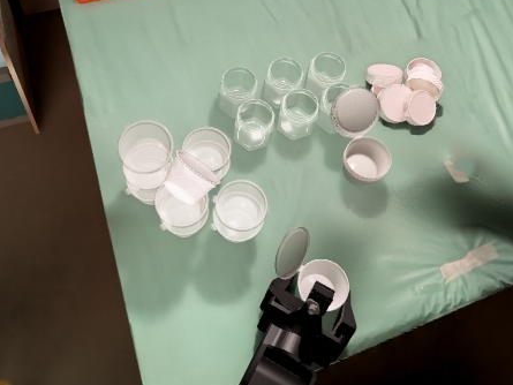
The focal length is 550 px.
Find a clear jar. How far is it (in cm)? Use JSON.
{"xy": [298, 107], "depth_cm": 90.7}
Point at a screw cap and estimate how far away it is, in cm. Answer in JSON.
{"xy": [417, 110], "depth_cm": 88.2}
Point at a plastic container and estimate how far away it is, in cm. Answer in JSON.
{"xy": [188, 171], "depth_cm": 68.6}
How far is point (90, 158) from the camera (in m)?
1.468
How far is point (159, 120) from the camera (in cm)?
88.9
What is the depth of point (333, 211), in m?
0.831
